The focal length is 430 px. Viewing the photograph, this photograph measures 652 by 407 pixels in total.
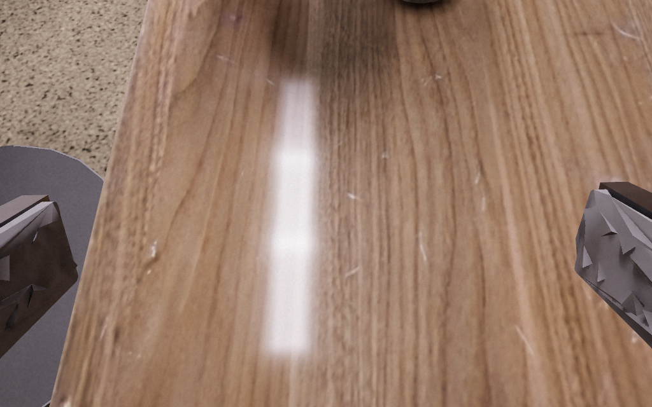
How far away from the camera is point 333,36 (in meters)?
0.272

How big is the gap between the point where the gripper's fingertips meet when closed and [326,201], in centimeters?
15.6

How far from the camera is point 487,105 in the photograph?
0.815 feet

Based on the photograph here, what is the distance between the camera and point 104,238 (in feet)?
0.734

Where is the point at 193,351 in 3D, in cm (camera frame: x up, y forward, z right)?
(-6.9, 20.1, -6.2)

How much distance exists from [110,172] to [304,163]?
10.7 cm

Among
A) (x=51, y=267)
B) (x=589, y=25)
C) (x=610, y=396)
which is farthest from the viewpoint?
(x=589, y=25)

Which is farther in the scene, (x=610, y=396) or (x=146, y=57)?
(x=146, y=57)

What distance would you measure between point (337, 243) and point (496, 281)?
3.13 inches

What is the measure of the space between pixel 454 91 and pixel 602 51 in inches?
3.74

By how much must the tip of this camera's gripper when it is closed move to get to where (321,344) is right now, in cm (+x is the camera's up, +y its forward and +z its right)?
(-6.0, 12.8, -0.2)

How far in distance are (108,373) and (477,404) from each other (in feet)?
0.545

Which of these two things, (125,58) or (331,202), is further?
(125,58)

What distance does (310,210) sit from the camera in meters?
0.227

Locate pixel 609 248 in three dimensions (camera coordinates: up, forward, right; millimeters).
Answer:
(-7, 64, 42)

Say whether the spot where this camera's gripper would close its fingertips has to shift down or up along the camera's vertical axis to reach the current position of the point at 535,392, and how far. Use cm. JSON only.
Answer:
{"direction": "down", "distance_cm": 7.7}

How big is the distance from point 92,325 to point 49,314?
2.113ft

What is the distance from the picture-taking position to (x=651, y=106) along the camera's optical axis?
9.64 inches

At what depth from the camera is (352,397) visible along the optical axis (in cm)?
19.1

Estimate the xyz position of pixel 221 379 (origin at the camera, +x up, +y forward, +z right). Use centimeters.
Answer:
(-8.0, 19.6, -4.7)

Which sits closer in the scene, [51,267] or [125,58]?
[51,267]

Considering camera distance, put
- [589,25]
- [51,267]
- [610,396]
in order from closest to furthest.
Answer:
[51,267] → [610,396] → [589,25]

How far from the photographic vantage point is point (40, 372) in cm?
69.4

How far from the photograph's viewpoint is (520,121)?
244 mm

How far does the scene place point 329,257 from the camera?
21.6 cm

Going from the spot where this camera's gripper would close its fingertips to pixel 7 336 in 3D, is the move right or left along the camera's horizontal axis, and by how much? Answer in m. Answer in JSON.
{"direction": "left", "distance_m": 0.043}

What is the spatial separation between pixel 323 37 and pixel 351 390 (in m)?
0.204
